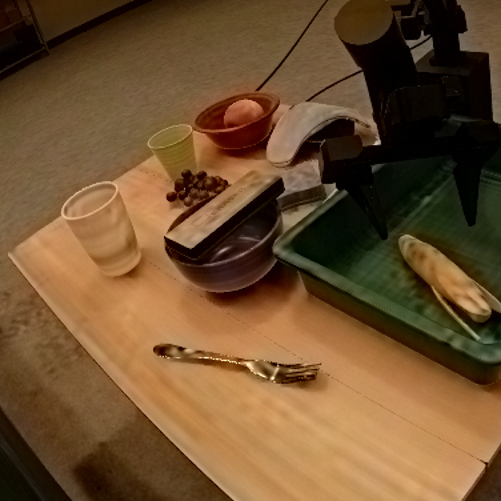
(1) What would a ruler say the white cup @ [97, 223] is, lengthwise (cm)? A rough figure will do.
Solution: 13 cm
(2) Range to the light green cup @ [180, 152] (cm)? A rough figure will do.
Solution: 83 cm
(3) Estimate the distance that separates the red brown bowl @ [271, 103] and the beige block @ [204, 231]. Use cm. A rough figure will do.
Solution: 43 cm
